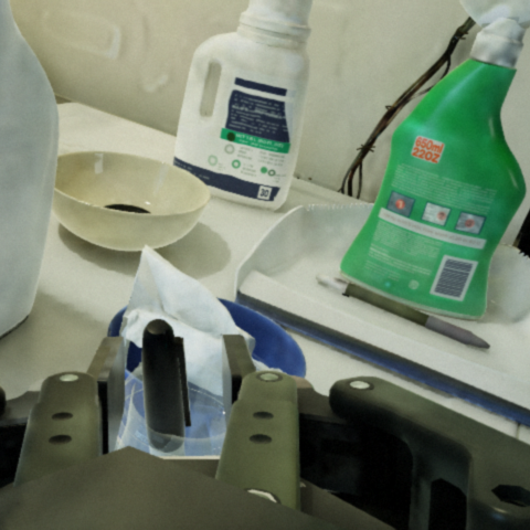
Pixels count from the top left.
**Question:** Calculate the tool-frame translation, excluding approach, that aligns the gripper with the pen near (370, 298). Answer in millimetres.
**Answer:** 151 to the right, 52 down

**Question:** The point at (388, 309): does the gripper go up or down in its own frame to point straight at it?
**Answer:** down

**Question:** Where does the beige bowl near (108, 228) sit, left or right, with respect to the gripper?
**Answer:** left

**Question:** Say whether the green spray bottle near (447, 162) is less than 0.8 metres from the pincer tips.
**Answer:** Yes.

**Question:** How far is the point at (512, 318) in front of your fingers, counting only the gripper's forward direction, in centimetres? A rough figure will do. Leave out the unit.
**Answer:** 35

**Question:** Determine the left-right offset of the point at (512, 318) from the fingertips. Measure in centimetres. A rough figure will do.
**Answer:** 28 to the right

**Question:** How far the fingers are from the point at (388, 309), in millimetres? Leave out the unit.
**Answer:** 364

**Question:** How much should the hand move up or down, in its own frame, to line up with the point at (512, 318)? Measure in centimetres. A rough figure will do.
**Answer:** 7 down

